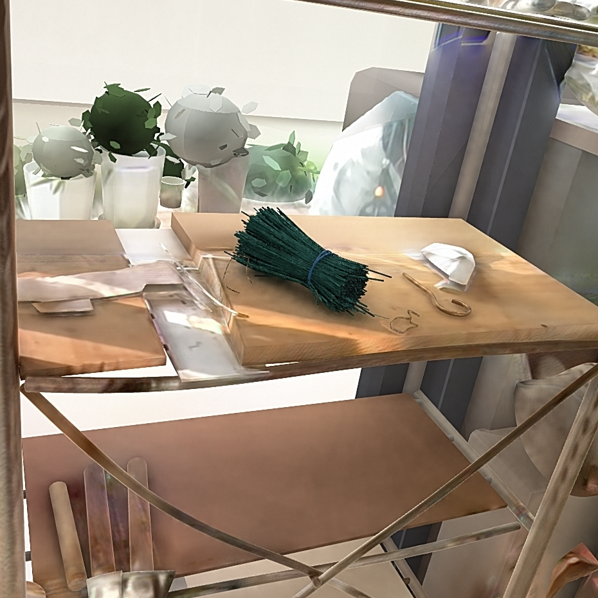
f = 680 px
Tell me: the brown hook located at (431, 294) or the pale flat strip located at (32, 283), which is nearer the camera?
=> the pale flat strip
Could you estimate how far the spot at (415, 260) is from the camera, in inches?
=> 29 inches
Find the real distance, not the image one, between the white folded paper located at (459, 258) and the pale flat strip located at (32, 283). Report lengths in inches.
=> 17 inches
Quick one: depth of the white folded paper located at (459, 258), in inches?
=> 29 inches
